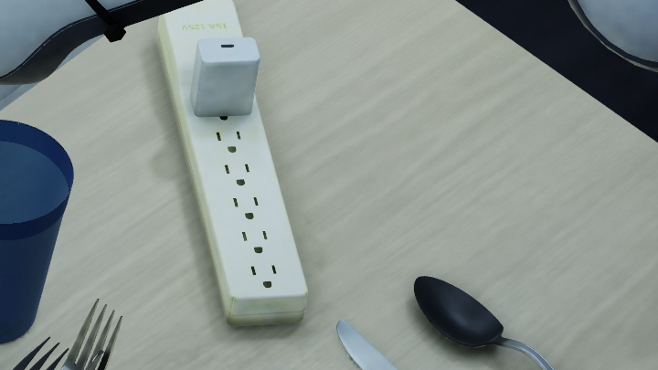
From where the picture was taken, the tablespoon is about 226 centimetres away.
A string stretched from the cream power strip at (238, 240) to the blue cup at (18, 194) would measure 14 centimetres.
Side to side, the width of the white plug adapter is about 4 centimetres.
